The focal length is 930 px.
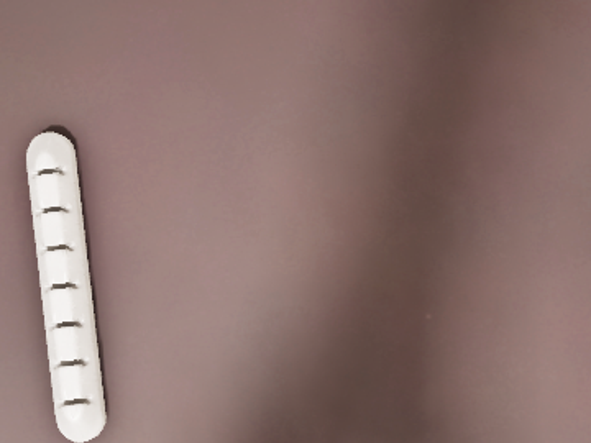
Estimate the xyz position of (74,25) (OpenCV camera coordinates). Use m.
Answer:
(-0.091, -0.081, 0.387)

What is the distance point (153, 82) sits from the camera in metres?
0.385

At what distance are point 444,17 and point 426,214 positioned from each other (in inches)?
3.20

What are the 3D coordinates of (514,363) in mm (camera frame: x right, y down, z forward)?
(88, 57, 375)

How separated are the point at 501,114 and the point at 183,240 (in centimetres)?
14.0

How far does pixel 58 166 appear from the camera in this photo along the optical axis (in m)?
0.371

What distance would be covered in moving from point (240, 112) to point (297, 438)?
0.135 metres

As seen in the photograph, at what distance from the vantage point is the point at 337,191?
380 millimetres

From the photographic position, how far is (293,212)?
38.0cm

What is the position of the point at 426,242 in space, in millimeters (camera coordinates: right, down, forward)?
(53, 8, 378)

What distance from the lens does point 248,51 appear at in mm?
385

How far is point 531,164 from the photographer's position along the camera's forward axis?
1.244ft

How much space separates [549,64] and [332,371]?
15.3 centimetres

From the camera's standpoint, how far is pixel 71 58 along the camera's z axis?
0.386m

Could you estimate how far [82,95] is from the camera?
0.385 metres

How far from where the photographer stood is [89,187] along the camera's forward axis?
0.383 meters

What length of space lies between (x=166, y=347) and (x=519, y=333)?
143 mm

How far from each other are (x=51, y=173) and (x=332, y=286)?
121 mm
